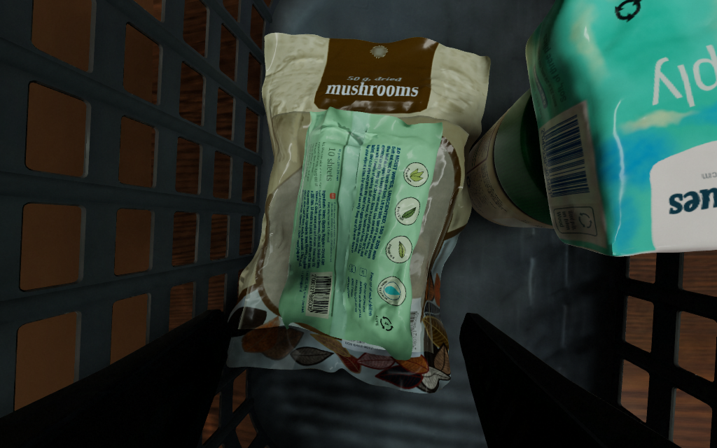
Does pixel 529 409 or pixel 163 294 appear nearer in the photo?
pixel 529 409

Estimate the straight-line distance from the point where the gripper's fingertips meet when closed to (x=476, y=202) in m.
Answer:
0.11

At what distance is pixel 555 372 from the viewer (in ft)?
0.19

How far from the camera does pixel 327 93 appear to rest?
0.458 ft

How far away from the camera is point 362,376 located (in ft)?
0.50

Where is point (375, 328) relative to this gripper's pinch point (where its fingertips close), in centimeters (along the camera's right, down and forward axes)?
(1.4, 1.7, 3.5)

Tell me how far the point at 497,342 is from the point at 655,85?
0.08 metres

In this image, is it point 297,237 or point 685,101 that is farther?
point 297,237

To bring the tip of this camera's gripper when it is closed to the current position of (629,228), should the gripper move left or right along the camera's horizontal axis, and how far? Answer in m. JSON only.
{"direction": "right", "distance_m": 0.074}

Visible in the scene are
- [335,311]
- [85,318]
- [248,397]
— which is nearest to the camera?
[85,318]

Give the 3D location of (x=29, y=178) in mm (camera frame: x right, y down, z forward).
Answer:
(-96, -13, 71)

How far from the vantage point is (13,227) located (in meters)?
0.07

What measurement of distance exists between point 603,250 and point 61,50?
32.7 centimetres

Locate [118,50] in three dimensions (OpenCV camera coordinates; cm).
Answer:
(-9.0, -6.5, 9.1)

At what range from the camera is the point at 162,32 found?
10.5 cm

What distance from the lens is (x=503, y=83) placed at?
0.17 meters

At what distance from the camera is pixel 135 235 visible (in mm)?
225

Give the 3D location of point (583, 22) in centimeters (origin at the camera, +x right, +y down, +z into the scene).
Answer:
(5.8, -5.2, 6.3)

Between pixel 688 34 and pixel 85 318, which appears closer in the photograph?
pixel 688 34

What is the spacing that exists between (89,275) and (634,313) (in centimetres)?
31.6

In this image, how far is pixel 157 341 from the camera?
67 millimetres

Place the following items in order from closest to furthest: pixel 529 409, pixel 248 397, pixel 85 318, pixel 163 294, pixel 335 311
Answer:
pixel 529 409 < pixel 85 318 < pixel 163 294 < pixel 335 311 < pixel 248 397

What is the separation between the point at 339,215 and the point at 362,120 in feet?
0.17

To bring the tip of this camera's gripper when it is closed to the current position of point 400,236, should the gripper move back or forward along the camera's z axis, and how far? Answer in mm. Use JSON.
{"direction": "forward", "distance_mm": 27}

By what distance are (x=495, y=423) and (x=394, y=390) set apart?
12.5cm

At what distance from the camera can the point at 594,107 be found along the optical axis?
0.205 feet

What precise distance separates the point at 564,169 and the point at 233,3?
304 millimetres
